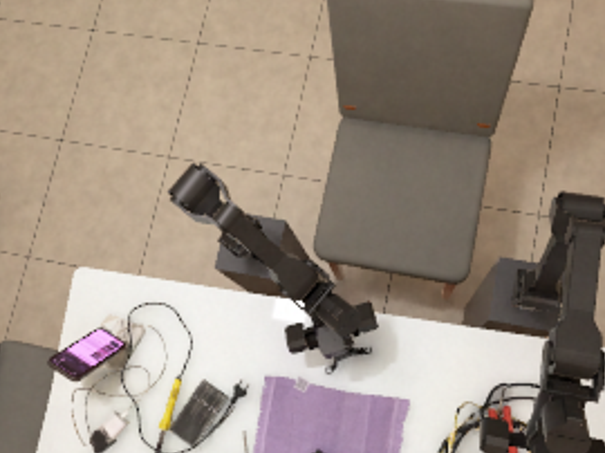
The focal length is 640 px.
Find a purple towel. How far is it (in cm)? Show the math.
Location: (375, 438)
Opposite edges: (259, 416), (400, 446)
Span in pixels = √((400 - 259)² + (446 - 416)²) = 144 px
Physical span ≈ 30.6 cm
Depth = focal length × physical span / span in pixels = 640 × 30.6 / 144 = 136.0 cm
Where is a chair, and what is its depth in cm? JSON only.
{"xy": [397, 135], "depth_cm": 178.1}
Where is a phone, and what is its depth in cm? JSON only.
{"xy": [86, 362], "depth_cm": 132.7}
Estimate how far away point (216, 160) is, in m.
2.37
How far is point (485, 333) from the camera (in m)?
1.36
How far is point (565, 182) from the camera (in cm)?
216.2
